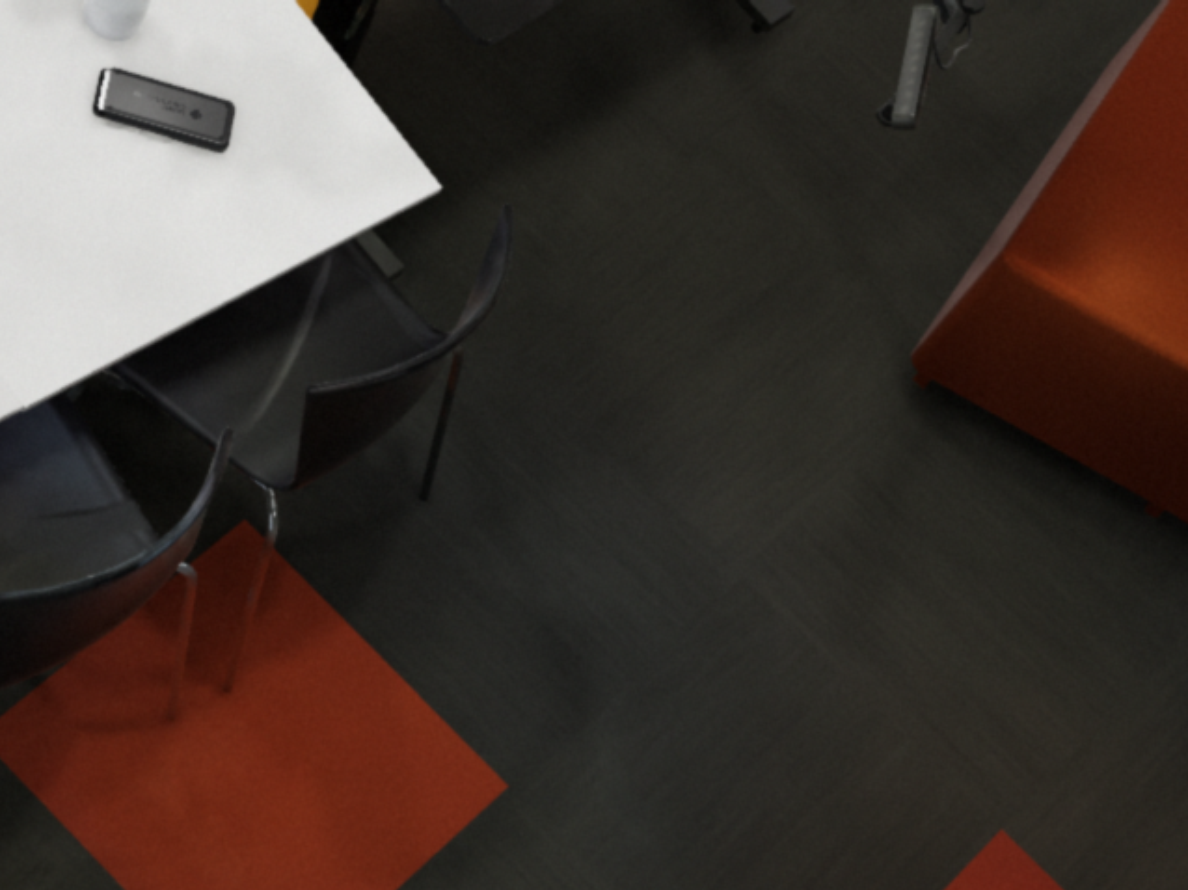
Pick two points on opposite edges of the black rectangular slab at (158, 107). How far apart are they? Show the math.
True span ≈ 18.8 cm
Edge pixels: (106, 92), (232, 129)
Span in pixels = √((232 − 106)² + (129 − 92)²) = 131 px
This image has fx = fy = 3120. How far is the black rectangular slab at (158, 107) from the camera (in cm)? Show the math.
Depth = focal length × true span ÷ span in pixels = 3120 × 18.8 ÷ 131 = 447.8 cm
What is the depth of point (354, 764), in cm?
495.7
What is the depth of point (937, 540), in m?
5.425
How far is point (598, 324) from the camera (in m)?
5.432
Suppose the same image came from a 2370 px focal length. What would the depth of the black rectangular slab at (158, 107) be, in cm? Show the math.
Depth = focal length × true span ÷ span in pixels = 2370 × 18.8 ÷ 131 = 340.1 cm
